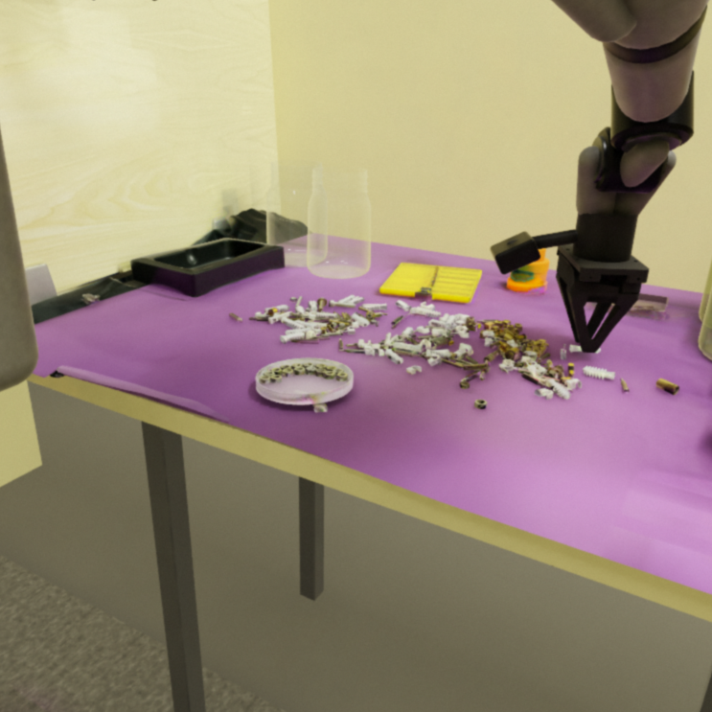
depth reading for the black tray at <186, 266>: 98.3 centimetres
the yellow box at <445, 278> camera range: 94.9 centimetres
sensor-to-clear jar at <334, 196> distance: 92.1 centimetres
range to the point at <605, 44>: 43.9 centimetres
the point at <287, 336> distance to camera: 73.8 centimetres
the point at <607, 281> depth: 68.4 centimetres
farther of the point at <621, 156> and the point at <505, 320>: the point at <505, 320>
